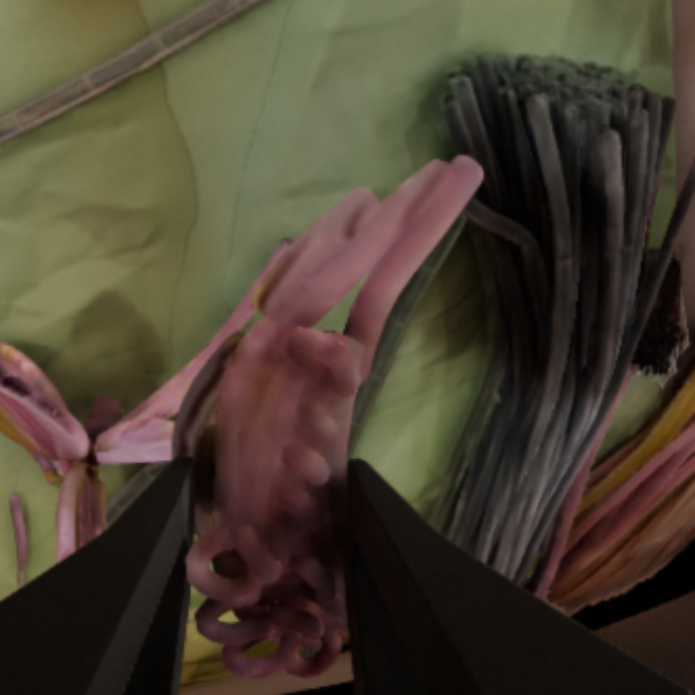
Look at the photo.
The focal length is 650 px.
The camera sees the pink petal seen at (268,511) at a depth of 4.1 inches.
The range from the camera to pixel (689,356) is 11.8 inches.
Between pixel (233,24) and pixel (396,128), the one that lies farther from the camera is pixel (396,128).
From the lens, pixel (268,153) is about 8.3 inches away.
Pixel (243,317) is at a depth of 8.9 inches.
